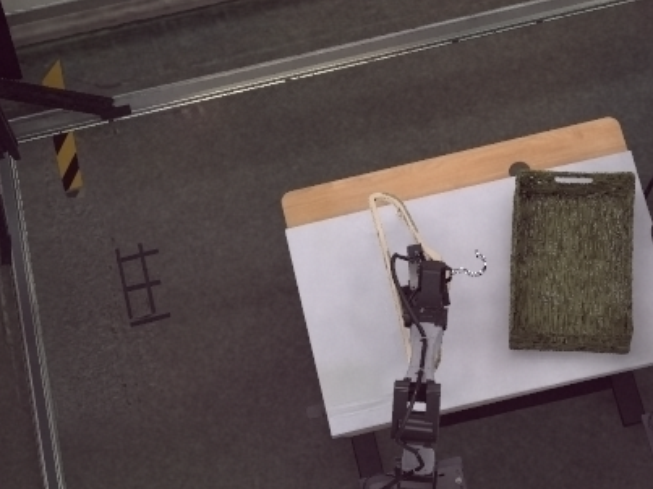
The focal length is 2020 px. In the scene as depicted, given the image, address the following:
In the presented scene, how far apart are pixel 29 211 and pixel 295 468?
1000mm

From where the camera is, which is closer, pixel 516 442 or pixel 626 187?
pixel 626 187

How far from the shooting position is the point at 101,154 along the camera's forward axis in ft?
17.622

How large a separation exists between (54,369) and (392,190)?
3.611 feet

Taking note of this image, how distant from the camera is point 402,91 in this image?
538.7 centimetres

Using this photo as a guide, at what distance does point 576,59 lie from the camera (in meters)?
5.391

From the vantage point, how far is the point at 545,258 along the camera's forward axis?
4488 millimetres

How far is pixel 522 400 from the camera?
445.5cm

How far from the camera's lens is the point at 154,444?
16.622 feet

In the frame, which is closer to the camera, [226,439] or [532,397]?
[532,397]

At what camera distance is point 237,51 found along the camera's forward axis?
215.00 inches

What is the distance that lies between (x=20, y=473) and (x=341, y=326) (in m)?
1.070

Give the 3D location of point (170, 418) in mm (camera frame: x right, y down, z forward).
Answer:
(-391, 438, 5089)

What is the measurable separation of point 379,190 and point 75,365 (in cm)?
103.3

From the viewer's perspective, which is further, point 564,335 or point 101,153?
point 101,153

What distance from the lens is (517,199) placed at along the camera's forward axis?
14.499ft

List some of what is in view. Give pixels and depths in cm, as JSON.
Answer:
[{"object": "green woven basket", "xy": [548, 326], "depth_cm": 442.0}]

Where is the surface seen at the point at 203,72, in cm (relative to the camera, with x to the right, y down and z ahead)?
(-33.1, -46.4, 544.4)
